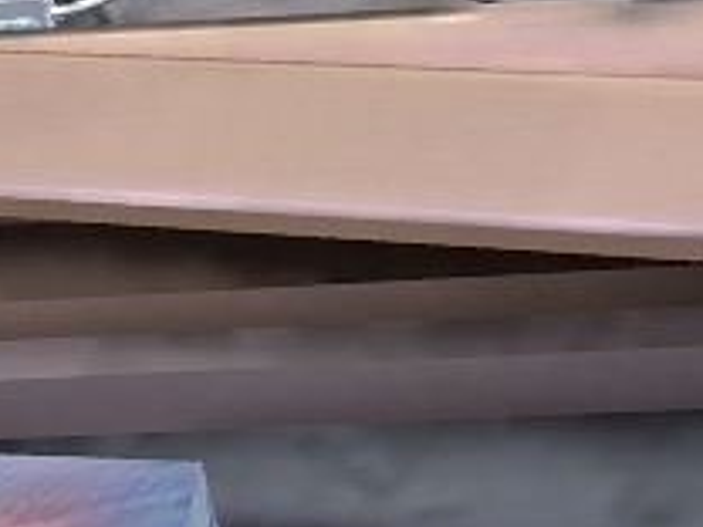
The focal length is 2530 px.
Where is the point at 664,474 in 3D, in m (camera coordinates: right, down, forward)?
(0.040, 0.027, 0.327)

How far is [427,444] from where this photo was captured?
337 mm

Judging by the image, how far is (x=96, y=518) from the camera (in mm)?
295

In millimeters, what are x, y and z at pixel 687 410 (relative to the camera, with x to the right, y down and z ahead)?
(44, 19, 336)

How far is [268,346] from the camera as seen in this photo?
13.36 inches

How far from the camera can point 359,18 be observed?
1.215 feet

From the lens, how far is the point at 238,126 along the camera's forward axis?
13.41 inches

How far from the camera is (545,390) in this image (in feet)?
1.10

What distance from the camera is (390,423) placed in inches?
13.44

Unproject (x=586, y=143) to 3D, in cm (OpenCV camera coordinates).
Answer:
(3.0, -1.5, 32.8)

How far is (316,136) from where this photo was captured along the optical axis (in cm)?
33.6

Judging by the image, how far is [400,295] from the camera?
33.7 centimetres

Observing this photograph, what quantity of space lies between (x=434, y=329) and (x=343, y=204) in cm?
2.7
